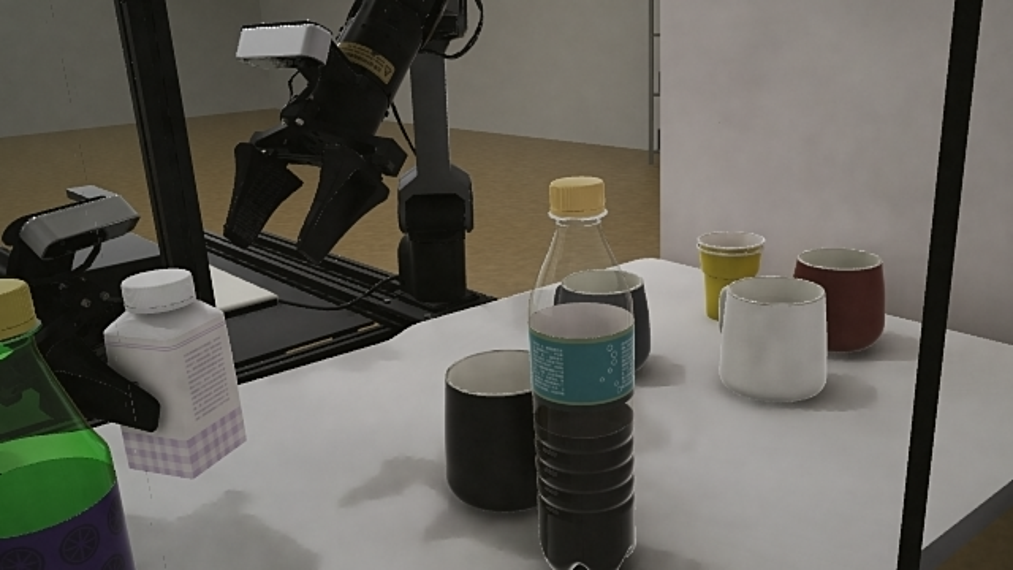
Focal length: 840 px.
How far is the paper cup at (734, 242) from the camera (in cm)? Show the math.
Physical size: about 7.4 cm
Endpoints: (696, 242), (765, 242)
Size in the image = 765 - 696 = 69 px
Depth = focal length * physical size / size in the image = 840 * 7.4 / 69 = 90.1 cm
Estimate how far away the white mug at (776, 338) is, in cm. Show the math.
Physical size: about 8.8 cm
Endpoints: (721, 338), (825, 338)
Size in the image = 825 - 721 = 104 px
Depth = focal length * physical size / size in the image = 840 * 8.8 / 104 = 71.1 cm
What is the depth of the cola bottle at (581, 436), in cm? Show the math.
Physical size: about 20.9 cm
Endpoints: (580, 217), (583, 565)
Size in the image = sqrt((583 - 580)^2 + (565 - 217)^2) = 348 px
Depth = focal length * physical size / size in the image = 840 * 20.9 / 348 = 50.4 cm
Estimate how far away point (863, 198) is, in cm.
92.5
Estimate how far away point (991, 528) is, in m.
1.79
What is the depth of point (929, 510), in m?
0.57
